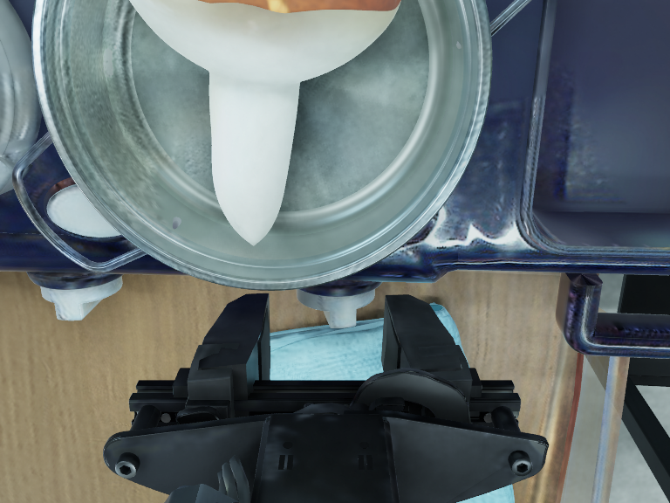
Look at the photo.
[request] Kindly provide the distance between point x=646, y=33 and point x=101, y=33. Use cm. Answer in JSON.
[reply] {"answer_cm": 16.1}
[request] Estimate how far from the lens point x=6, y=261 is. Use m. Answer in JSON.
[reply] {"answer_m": 0.219}
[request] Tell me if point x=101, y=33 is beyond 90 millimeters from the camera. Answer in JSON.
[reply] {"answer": true}
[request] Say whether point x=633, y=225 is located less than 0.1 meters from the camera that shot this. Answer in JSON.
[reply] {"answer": false}
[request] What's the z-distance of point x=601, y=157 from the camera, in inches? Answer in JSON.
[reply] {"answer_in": 8.8}
